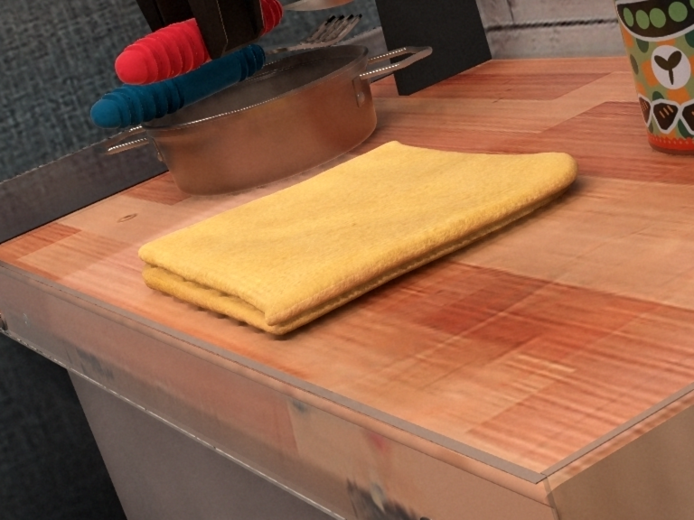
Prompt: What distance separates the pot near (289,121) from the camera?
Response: 56.2 centimeters

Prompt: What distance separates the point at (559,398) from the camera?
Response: 29.8 centimeters

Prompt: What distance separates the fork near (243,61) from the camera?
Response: 61.3 centimeters

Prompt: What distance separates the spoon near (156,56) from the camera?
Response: 53.5 centimeters

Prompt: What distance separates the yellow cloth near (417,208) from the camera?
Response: 43.1 centimeters

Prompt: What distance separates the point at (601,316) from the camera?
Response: 33.4 centimeters

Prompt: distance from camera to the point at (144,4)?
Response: 56.3 centimeters

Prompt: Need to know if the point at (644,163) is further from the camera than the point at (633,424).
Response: yes

